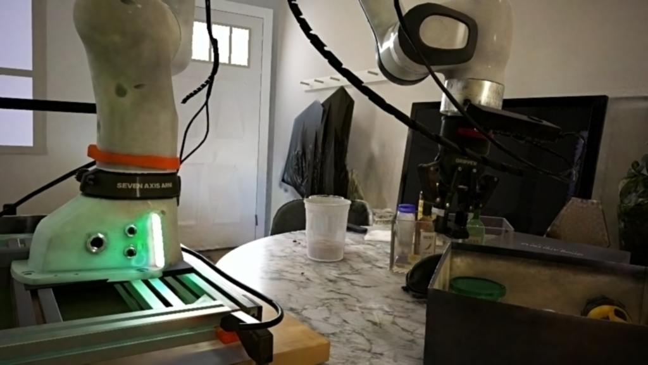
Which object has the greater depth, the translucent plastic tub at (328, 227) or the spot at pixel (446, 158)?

The translucent plastic tub at (328, 227).

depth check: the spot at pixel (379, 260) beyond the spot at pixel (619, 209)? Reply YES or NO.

NO.

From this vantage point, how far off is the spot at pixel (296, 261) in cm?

109.9cm.

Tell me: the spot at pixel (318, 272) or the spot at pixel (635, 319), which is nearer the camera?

The spot at pixel (635, 319).

